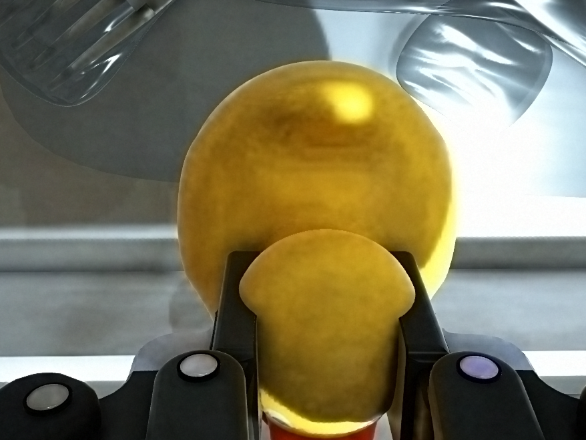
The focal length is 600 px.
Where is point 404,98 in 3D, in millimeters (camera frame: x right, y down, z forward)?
(21, -23, 116)

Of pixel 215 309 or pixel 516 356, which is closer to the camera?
pixel 516 356

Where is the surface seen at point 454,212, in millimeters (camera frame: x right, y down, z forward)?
(35, -2, 131)

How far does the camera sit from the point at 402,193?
0.120 metres

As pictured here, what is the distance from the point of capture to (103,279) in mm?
217

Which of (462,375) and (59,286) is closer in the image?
(462,375)

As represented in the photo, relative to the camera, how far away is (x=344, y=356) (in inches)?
3.62

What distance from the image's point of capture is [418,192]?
121 mm

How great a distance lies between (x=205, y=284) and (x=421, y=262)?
4.7 cm

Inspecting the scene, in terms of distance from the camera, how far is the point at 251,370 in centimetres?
8.8

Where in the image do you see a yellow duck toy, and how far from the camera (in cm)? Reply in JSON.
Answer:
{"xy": [299, 170], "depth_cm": 11.6}

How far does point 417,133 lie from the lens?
0.117m

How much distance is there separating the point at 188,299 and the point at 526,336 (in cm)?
11.0

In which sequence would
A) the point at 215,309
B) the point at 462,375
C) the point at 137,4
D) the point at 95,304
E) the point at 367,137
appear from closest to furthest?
1. the point at 462,375
2. the point at 367,137
3. the point at 215,309
4. the point at 137,4
5. the point at 95,304

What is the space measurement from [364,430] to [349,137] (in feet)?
0.178

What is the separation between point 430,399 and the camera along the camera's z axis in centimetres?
7.9

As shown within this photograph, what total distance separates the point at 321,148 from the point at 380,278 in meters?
0.030

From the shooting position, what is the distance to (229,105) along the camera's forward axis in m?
0.119
